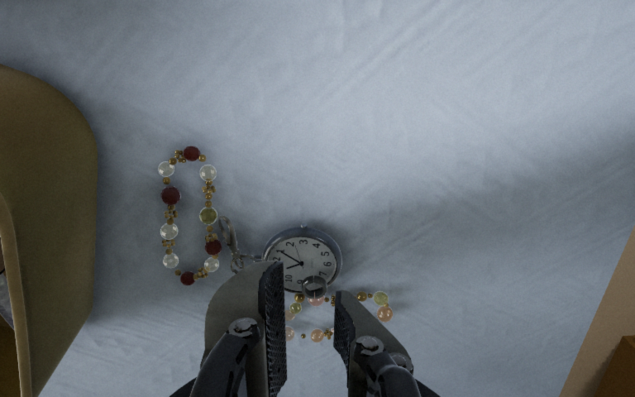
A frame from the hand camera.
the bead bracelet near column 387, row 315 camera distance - 18.1 cm
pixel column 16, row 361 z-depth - 18.0 cm
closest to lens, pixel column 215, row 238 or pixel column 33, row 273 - pixel column 33, row 273
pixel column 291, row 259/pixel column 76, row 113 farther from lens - pixel column 291, row 259
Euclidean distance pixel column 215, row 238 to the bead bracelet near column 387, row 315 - 10.0 cm
